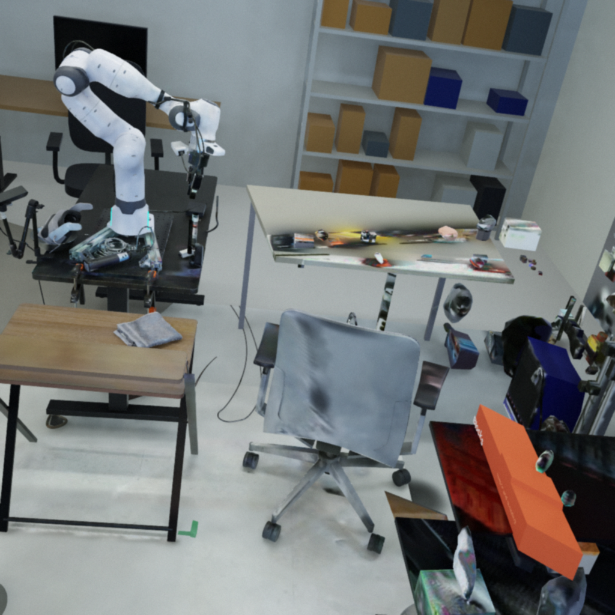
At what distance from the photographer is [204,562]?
8.321 ft

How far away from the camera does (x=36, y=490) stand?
2.72 meters

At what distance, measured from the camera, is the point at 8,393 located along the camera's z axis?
3.18m

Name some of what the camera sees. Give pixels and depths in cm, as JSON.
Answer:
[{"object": "black cylinder", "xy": [89, 264], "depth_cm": 259.6}, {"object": "grey towel", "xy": [161, 331], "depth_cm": 246.5}, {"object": "office chair", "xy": [334, 399], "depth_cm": 239.8}, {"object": "headset", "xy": [63, 228], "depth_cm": 264.5}]

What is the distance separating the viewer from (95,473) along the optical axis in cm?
283.5

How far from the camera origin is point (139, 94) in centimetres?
253.3

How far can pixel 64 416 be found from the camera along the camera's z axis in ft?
10.17

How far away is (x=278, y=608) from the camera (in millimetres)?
2416

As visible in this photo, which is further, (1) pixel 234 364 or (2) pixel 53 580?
(1) pixel 234 364

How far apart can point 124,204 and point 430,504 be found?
173.0 cm

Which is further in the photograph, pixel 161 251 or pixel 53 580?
pixel 161 251

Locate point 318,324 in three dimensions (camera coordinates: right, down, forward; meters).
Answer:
(0.034, 0.053, 2.204)

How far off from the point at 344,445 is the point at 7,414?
1216mm

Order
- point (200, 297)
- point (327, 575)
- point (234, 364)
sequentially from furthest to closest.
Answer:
point (200, 297), point (234, 364), point (327, 575)

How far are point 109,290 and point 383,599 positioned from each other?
4.958 feet

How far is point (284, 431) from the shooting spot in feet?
8.28

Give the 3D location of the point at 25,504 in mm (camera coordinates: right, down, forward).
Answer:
(-1054, 735, 2655)

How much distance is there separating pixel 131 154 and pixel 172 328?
2.166 ft
